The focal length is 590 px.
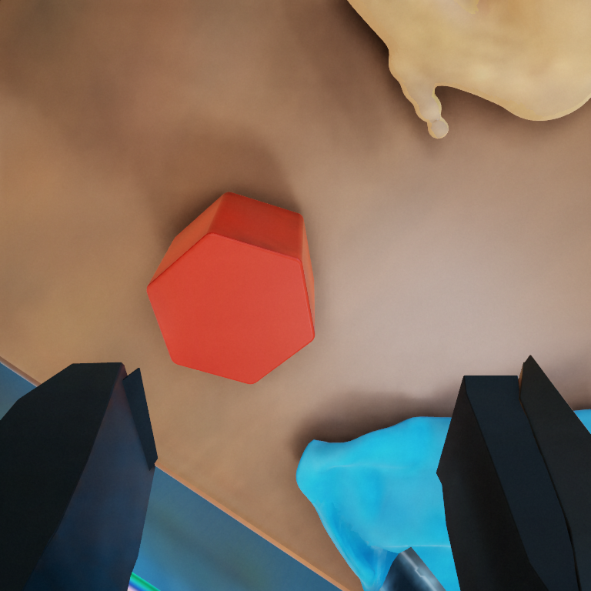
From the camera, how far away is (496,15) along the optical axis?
105mm

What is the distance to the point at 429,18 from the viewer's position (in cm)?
10.3

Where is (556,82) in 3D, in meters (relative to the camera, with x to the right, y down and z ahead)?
(0.046, -0.037, 0.104)

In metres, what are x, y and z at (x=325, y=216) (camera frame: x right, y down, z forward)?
(0.007, -0.018, 0.136)

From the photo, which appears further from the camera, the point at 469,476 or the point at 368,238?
the point at 368,238

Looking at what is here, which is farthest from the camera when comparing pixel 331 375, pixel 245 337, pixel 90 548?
pixel 331 375

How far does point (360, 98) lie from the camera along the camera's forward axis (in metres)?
0.12

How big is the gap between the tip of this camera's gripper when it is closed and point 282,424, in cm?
7.7

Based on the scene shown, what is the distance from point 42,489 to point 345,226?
9.2 centimetres

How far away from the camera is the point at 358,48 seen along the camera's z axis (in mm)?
119

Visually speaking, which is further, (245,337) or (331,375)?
(331,375)

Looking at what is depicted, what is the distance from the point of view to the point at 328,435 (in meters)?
0.16

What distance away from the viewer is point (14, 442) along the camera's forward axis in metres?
0.07

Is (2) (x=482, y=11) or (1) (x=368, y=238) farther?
(1) (x=368, y=238)

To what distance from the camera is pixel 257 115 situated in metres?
0.13

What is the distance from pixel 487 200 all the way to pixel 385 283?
30 mm

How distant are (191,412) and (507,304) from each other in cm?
8.8

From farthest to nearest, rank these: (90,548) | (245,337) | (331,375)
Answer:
(331,375) → (245,337) → (90,548)

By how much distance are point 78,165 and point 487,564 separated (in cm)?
11.2

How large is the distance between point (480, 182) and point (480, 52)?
33 mm

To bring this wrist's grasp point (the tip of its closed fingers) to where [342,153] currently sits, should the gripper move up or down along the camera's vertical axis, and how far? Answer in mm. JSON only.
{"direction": "up", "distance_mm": 47}

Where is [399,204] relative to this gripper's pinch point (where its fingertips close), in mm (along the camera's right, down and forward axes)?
(24, -37, 45)

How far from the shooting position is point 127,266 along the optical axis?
14.2 cm

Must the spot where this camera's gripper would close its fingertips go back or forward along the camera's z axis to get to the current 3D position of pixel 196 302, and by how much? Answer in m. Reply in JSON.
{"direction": "forward", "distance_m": 0.027}

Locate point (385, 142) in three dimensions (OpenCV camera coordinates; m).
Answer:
(0.019, -0.033, 0.128)

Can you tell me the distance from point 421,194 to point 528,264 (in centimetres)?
3.2

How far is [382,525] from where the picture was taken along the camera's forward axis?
0.531 feet
